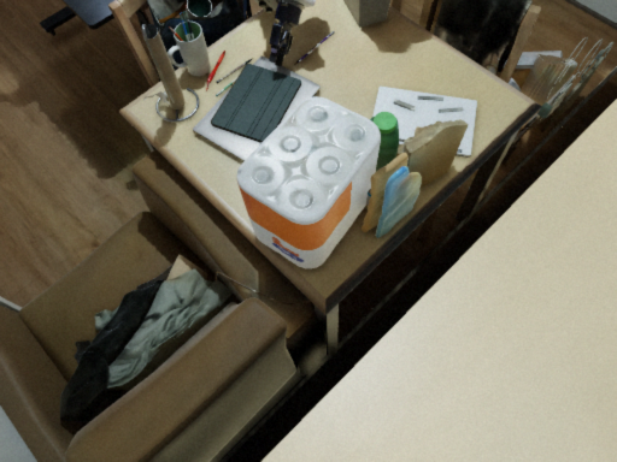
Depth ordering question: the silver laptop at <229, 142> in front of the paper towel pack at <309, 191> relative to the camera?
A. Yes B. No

B

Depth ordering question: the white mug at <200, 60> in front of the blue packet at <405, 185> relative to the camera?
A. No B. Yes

A

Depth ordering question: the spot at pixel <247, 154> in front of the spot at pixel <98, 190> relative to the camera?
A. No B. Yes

B

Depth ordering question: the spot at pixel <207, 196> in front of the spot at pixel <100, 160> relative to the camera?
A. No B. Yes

B

